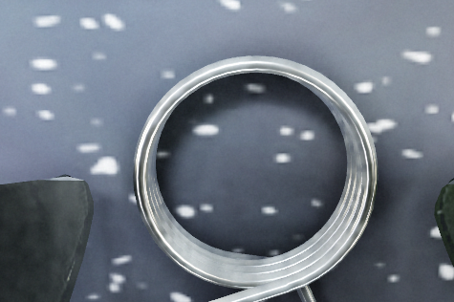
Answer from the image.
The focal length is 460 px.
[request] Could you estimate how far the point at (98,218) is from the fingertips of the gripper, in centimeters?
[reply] about 5.0 centimeters
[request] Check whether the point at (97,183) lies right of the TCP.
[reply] nope
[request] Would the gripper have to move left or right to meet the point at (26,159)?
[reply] left
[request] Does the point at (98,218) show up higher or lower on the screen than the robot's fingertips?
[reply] lower
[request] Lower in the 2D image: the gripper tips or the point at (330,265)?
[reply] the point at (330,265)
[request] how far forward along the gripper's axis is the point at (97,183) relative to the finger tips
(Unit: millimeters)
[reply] about 11 millimeters
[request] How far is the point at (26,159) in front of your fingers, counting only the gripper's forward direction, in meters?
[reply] about 0.014 meters
